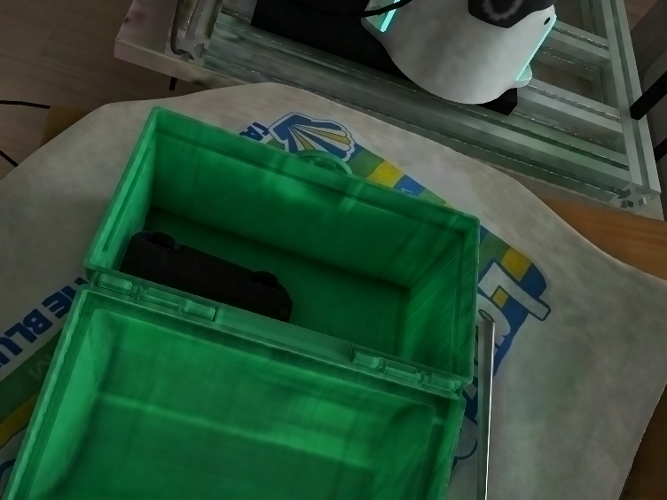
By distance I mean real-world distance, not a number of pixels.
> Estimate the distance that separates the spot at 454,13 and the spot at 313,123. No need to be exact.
12 inches.
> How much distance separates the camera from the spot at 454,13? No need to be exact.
24 inches.
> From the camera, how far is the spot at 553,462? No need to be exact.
12 inches.
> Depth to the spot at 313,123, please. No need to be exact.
15 inches.
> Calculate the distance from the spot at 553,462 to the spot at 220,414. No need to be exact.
6 inches.
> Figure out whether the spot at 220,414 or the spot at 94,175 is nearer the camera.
The spot at 220,414.
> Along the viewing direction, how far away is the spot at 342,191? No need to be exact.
11 inches.
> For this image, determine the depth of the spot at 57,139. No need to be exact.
12 inches.
